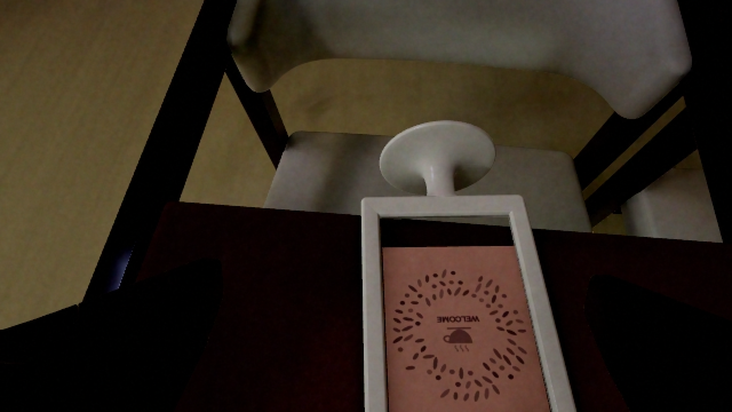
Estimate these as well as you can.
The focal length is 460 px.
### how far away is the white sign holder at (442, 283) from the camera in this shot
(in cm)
30.2

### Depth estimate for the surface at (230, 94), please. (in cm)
149.5

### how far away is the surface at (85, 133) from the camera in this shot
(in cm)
141.1

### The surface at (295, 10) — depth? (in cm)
65.6

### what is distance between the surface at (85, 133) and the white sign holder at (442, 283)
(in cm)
145.7

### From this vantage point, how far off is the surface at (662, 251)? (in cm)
32.1

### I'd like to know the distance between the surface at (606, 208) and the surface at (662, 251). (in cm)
61.7

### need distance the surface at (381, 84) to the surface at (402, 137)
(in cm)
123.3

